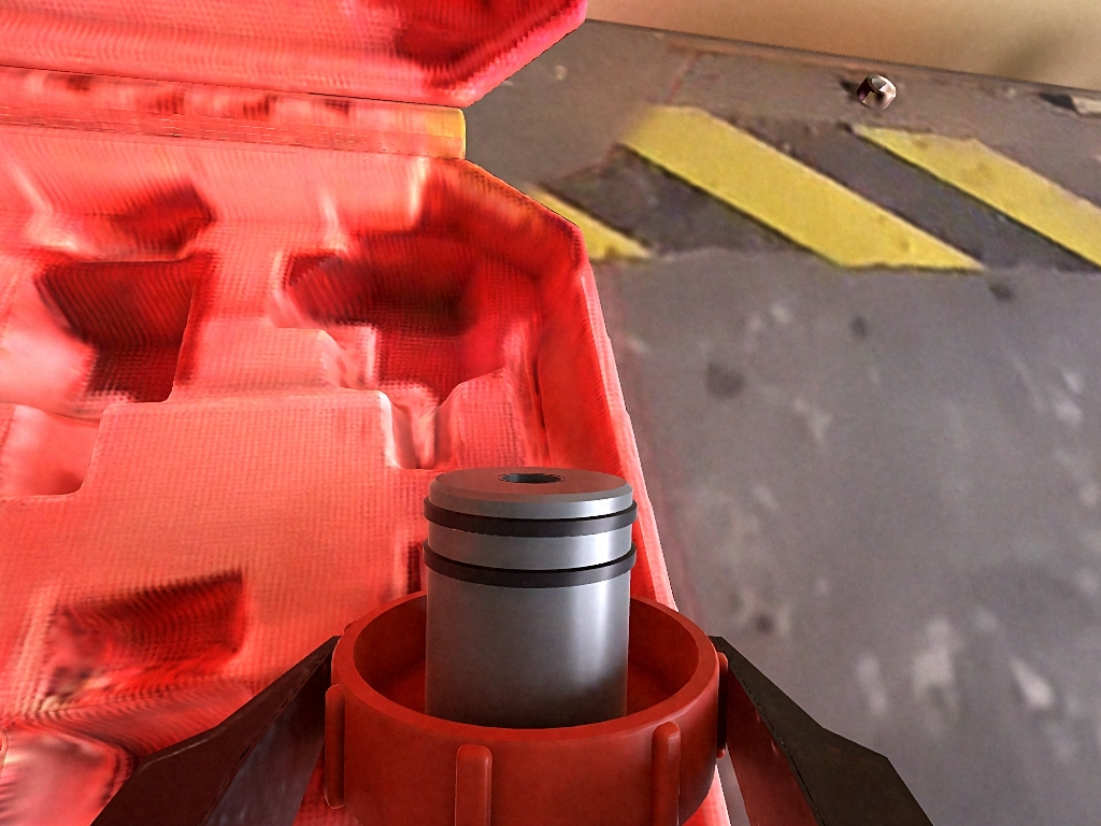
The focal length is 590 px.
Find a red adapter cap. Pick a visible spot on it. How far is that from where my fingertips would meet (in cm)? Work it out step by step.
Where the fingertips would meet: at (528, 639), depth ≈ 10.6 cm
Red adapter cap: at (544, 710), depth ≈ 8.1 cm
Forward = object depth - fingertip depth = 8.1 - 10.6 = -2.5 cm
Right of the fingertips ≈ 0.3 cm
Down from the fingertips ≈ 0.0 cm
Total distance = √(forward² + right² + down²) = √((-2.5)² + 0.3² + 0.0²) = 2.5 cm
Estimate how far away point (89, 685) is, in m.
0.109
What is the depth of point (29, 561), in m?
0.110
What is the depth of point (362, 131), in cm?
16.0
